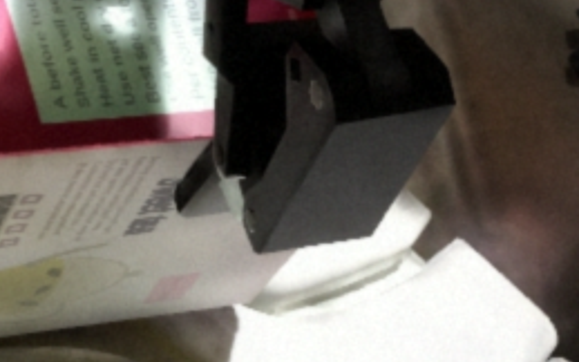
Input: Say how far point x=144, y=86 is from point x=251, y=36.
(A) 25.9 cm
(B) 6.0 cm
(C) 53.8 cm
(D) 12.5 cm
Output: (B) 6.0 cm
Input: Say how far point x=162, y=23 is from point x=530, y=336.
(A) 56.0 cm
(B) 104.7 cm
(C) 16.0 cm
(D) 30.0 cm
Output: (D) 30.0 cm
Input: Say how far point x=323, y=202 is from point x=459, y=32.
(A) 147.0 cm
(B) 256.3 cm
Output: (A) 147.0 cm
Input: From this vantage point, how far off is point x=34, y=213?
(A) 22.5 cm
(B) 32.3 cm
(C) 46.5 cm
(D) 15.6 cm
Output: (C) 46.5 cm
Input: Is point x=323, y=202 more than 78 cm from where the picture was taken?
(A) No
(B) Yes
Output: (A) No
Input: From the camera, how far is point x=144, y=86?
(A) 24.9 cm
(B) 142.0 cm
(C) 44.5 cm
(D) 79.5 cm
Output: (C) 44.5 cm
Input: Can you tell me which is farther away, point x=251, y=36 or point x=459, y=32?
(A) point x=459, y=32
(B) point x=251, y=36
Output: (A) point x=459, y=32
